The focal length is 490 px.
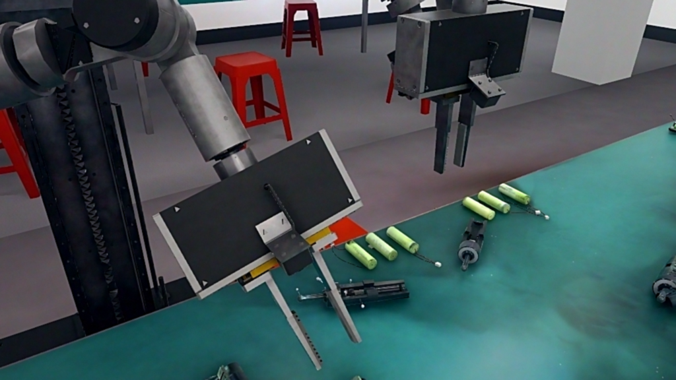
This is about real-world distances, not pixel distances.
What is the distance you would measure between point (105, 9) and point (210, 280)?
8.33 inches

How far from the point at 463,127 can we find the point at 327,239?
0.256 meters

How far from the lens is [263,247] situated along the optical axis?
412 millimetres

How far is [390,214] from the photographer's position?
2159 mm

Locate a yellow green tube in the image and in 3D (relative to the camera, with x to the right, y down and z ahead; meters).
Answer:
[387, 252], at (0.063, 0.080, 0.632)

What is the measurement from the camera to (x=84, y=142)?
2.860 feet

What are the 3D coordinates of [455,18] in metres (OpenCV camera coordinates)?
(0.117, -0.170, 0.490)

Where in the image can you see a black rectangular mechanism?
(386,289)

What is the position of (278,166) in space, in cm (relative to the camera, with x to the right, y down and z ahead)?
(-5.0, -2.0, 41.9)

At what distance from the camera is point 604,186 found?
820 mm

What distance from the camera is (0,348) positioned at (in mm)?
1048

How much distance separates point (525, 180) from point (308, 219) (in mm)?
536

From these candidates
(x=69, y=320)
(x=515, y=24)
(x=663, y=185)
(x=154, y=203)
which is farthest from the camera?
(x=154, y=203)

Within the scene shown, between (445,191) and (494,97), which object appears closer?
(494,97)

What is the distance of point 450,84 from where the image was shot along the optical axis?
20.63 inches

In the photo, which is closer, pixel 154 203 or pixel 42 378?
pixel 42 378

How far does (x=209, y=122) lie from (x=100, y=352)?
273 mm

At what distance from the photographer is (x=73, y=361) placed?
1.597 ft

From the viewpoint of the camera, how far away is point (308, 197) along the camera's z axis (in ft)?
1.397
